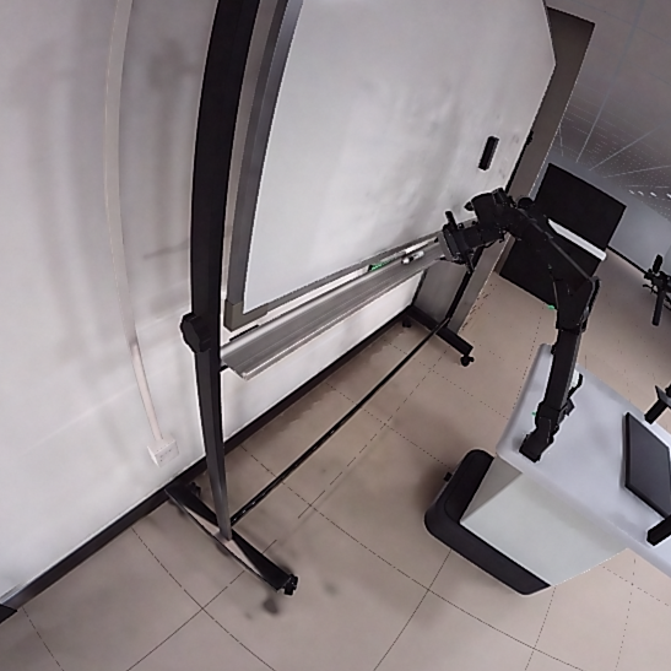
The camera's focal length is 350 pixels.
camera range to pixel (26, 270)	42.7 cm
Distance (pixel (153, 456), the laptop at (640, 482))	152.2 cm
nearer item, pixel (258, 559) vs pixel (26, 504)	pixel (26, 504)
sensor-to-pixel (52, 227) distance	43.7 cm
